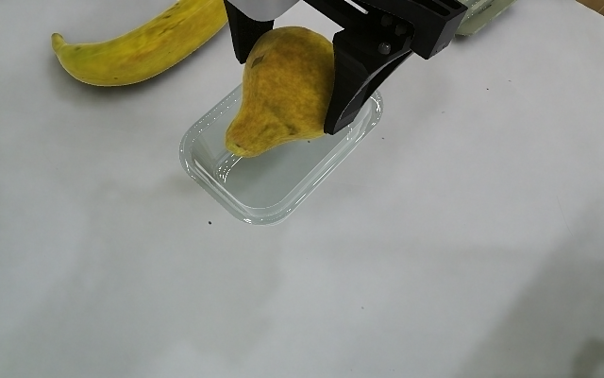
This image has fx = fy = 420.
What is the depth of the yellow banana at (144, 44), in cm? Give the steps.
Physical size ≈ 14.3 cm
Opposite edges: (63, 66), (224, 24)
Size in the image = √((224 - 63)² + (66 - 24)²) = 166 px
Distance from the camera = focal length × physical size / size in the image = 420 × 14.3 / 166 = 36.2 cm
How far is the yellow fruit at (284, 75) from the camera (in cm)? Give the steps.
Physical size ≈ 7.3 cm
Opposite edges: (272, 147), (294, 26)
Size in the image = √((294 - 272)² + (147 - 26)²) = 123 px
Distance from the camera = focal length × physical size / size in the image = 420 × 7.3 / 123 = 24.9 cm
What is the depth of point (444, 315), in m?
0.288
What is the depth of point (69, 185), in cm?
33.8
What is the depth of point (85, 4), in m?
0.419
